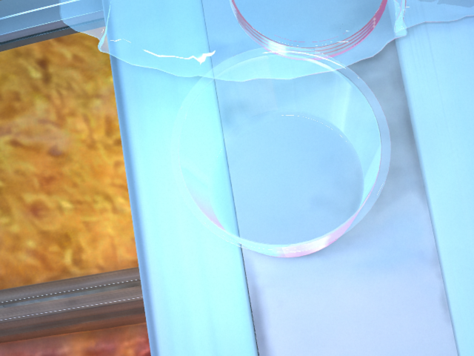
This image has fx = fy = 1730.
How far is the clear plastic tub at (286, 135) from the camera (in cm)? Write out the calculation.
Physical size ≈ 14.3 cm
Edges: (204, 225), (356, 73)
Size in pixels = √((356 − 204)² + (225 − 73)²) = 215 px
Distance from the camera = focal length × physical size ÷ size in pixels = 1730 × 14.3 ÷ 215 = 115.1 cm
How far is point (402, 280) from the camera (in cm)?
117.4
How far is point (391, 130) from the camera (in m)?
1.211
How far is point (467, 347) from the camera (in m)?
1.155
